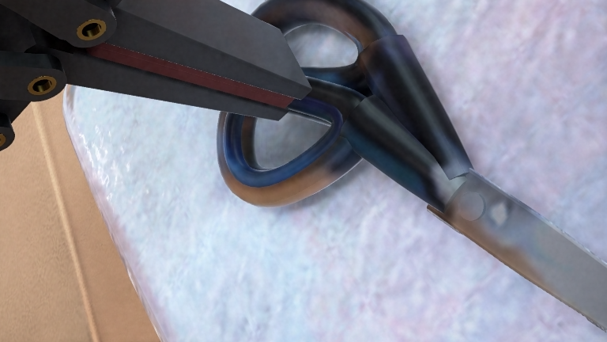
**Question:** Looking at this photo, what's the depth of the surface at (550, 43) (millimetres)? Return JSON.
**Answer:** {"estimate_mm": 257}

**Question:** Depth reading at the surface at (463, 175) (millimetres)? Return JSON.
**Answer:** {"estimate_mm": 262}

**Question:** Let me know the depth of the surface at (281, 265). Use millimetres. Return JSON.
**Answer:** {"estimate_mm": 307}

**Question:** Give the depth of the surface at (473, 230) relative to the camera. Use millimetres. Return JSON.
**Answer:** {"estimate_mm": 260}

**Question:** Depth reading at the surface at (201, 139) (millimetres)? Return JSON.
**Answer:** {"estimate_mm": 341}

